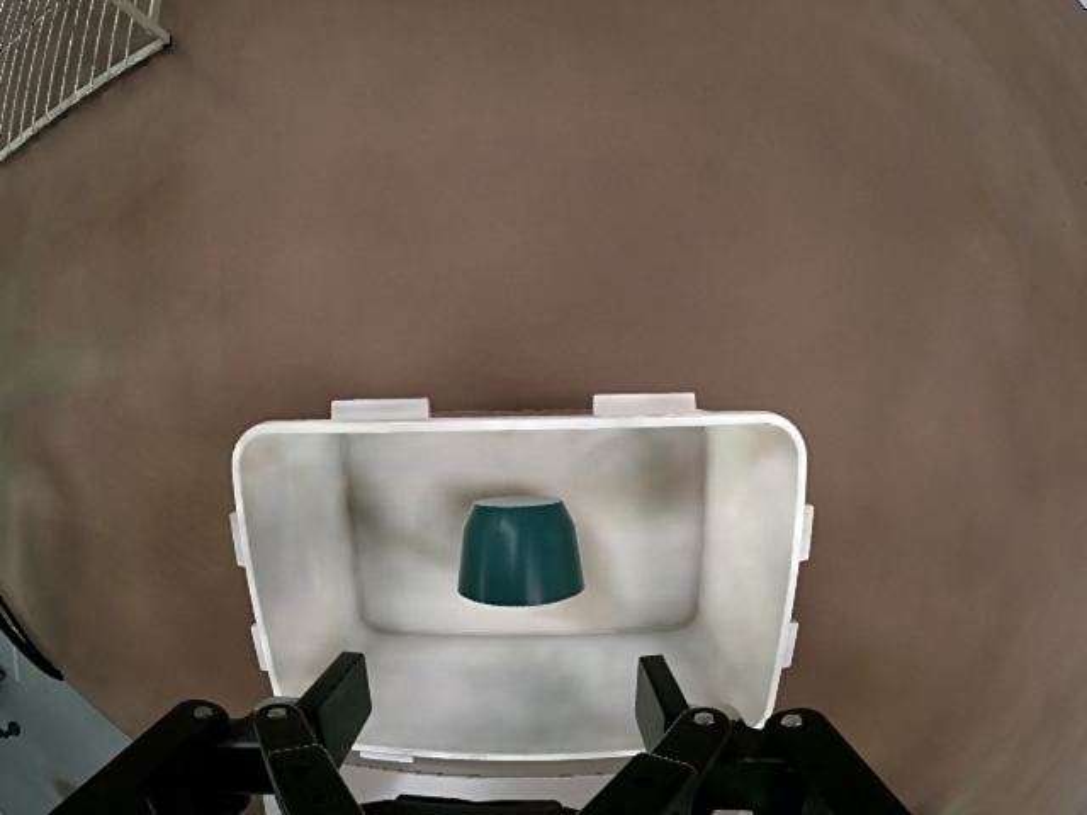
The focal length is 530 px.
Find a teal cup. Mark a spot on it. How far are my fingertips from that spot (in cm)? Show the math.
Where the fingertips would meet: pixel (504, 671), depth ~ 14.9 cm
Teal cup: pixel (503, 564), depth ~ 22.8 cm
Forward = object depth - fingertip depth = 22.8 - 14.9 = 7.9 cm
Right of the fingertips ~ -0.6 cm
Down from the fingertips ~ -1.1 cm
Straight-line distance = sqrt(forward**2 + right**2 + down**2) = sqrt(7.9**2 + (-0.6)**2 + (-1.1)**2) = 8.0 cm
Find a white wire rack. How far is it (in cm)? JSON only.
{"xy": [43, 121], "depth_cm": 25.2}
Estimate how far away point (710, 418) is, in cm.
17.7
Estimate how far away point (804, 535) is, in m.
0.185
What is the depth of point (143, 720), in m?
0.303
